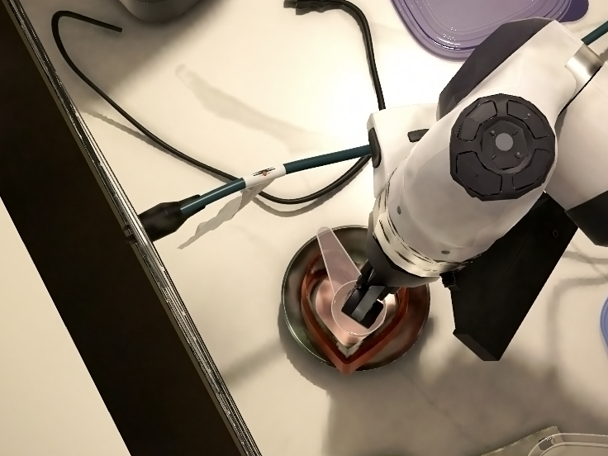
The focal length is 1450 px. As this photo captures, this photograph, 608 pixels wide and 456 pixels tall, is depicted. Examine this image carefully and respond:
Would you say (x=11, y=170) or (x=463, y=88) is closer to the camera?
(x=463, y=88)

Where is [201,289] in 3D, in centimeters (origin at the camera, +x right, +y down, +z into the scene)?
(-9.2, 5.6, 131.5)

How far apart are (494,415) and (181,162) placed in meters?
0.37

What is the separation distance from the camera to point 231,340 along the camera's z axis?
130.0 cm

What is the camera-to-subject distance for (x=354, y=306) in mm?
1143

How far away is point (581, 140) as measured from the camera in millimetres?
972

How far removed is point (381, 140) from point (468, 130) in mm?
152

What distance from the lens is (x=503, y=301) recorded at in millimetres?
1075

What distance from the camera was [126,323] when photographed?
2.25 metres

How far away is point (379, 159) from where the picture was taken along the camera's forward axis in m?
1.06

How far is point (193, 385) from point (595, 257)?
3.358 ft

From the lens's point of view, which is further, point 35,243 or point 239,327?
point 35,243

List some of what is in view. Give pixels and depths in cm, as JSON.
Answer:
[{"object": "dark teal cable", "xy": [242, 184], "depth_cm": 111.1}, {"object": "loose black cord", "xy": [96, 22], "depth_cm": 136.4}]

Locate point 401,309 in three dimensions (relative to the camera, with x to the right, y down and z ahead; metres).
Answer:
(0.086, 0.071, 1.270)

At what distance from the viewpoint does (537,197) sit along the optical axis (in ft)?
3.07

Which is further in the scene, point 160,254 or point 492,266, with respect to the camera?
point 160,254

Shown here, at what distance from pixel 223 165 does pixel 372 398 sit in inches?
10.14

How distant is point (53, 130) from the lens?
2342 millimetres
